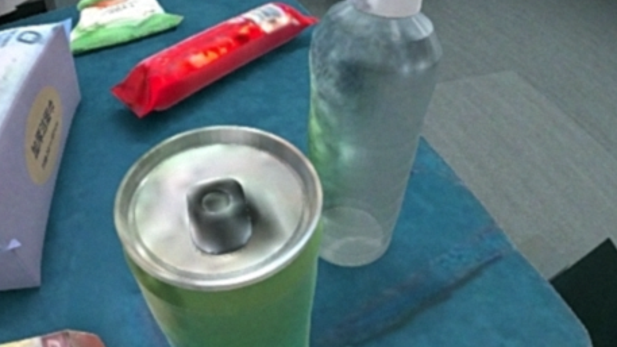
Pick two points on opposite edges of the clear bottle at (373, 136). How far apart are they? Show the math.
Actual span: about 5.4 cm
Edge pixels: (307, 126), (418, 144)
Span in pixels = sqrt((418 - 307)^2 + (144 - 126)^2) = 112 px
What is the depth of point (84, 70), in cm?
40.1
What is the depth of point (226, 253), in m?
0.094
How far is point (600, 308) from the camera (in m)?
0.905
